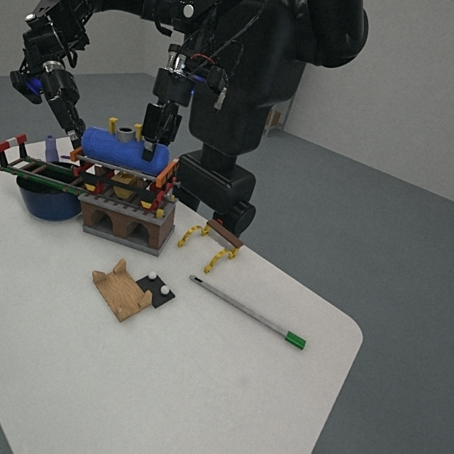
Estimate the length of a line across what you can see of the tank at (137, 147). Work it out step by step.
Physical size ≈ 16.8 cm
Edges: (91, 134), (169, 157)
Size in the image = √((169 − 91)² + (157 − 134)²) = 81 px
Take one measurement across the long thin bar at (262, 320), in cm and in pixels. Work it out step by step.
Physical size ≈ 27.2 cm
Edges: (189, 276), (304, 346)
Size in the image = √((304 − 189)² + (346 − 276)²) = 135 px
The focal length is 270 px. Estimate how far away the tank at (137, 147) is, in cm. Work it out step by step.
Depth = focal length × physical size / size in the image = 270 × 16.8 / 81 = 56.0 cm
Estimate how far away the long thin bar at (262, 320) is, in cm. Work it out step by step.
Depth = focal length × physical size / size in the image = 270 × 27.2 / 135 = 54.4 cm
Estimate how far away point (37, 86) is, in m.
0.64
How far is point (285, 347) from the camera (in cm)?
53.1
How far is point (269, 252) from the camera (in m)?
1.88
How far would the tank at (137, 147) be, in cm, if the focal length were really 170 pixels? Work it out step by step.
Depth = focal length × physical size / size in the image = 170 × 16.8 / 81 = 35.3 cm
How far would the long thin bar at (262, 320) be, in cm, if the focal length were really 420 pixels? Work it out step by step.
Depth = focal length × physical size / size in the image = 420 × 27.2 / 135 = 84.6 cm
